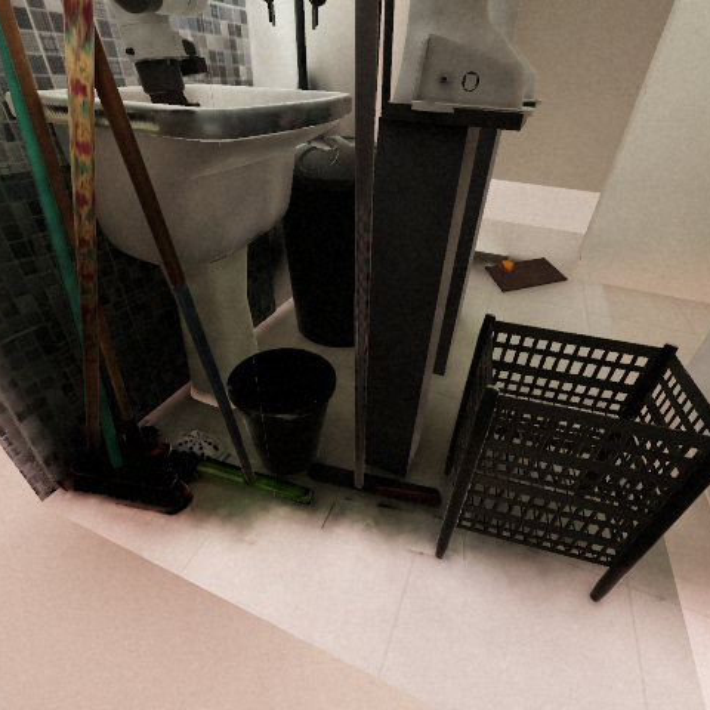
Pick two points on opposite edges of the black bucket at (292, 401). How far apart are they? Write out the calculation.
Actual size ≈ 32.1 cm
Edges: (265, 350), (317, 457)
Size in pixels = √((317 - 265)² + (457 - 350)²) = 119 px
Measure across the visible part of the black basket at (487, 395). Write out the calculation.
Actual size ≈ 42.9 cm
Edges: (568, 555), (624, 342)
Size in pixels = √((624 - 568)² + (555 - 342)²) = 220 px
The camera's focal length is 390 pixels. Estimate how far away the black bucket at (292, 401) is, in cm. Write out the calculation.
Distance = focal length · actual size / size in pixels = 390 · 32.1 / 119 = 105.2 cm
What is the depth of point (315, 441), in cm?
100.0
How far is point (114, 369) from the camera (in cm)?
86.7
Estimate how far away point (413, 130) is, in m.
0.597
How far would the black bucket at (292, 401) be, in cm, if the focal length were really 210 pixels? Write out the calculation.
Distance = focal length · actual size / size in pixels = 210 · 32.1 / 119 = 56.6 cm
